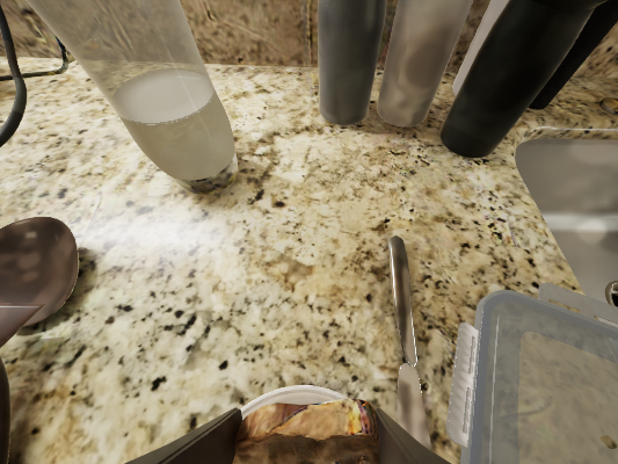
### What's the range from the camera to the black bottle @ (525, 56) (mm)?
191

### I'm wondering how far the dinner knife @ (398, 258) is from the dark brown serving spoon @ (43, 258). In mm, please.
315

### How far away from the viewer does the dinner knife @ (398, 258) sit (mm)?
218

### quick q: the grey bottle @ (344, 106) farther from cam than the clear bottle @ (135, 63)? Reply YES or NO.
YES

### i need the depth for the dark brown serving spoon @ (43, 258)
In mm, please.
237

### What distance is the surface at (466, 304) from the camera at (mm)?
201

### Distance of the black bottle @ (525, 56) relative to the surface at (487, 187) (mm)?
126

